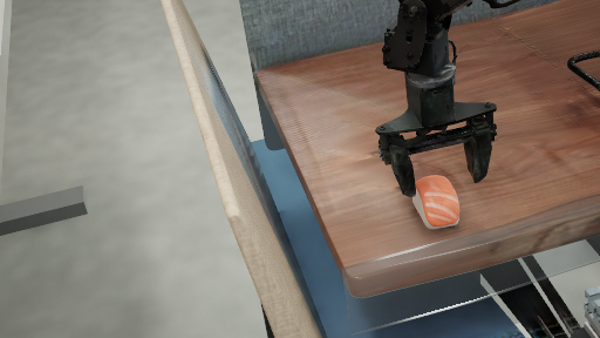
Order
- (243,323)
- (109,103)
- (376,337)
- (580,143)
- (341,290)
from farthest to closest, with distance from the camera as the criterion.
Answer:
1. (109,103)
2. (243,323)
3. (341,290)
4. (376,337)
5. (580,143)

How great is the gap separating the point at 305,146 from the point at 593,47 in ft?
1.193

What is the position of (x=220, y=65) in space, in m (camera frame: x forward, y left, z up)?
(2.631, 0.233, 0.305)

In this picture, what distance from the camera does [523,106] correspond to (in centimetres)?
94.8

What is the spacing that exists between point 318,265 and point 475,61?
0.306 meters

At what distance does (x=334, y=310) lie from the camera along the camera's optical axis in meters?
1.019

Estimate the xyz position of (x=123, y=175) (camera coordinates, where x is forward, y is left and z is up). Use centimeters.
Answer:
(221.2, 43.6, -1.6)

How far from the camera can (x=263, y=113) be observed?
44.34 inches

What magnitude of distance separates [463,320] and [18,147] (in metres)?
1.709

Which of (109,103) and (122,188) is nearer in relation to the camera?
(122,188)

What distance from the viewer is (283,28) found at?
42.18 inches

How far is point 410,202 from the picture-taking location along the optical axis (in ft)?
2.745

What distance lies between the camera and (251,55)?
42.52 inches

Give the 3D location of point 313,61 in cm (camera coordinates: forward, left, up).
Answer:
(109.3, -1.6, 13.1)

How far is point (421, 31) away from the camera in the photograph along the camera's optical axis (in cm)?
69.0

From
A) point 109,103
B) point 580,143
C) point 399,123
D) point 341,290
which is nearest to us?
point 399,123

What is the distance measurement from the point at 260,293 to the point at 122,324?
3.868 ft

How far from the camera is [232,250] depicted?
1.914 m

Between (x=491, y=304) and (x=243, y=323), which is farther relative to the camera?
(x=243, y=323)

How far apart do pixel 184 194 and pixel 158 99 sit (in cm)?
49.0

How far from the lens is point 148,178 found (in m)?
2.185

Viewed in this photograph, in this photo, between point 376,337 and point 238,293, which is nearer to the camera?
point 376,337

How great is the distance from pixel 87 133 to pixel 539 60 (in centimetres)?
162.2
